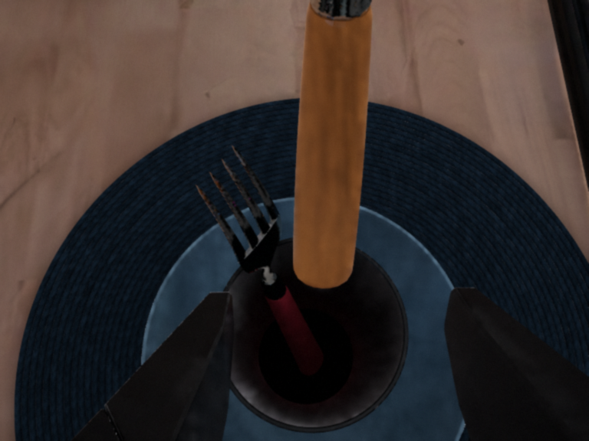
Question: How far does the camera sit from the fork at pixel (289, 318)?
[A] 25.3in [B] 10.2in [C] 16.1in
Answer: B

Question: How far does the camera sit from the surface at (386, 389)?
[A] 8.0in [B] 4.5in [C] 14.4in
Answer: A

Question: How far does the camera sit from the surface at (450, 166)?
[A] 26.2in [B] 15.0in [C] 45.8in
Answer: B

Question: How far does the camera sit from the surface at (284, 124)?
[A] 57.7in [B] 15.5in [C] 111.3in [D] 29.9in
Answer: B

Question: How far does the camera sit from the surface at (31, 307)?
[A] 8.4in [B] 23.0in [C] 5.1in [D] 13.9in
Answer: D

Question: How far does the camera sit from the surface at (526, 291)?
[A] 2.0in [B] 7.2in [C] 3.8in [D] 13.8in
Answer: D

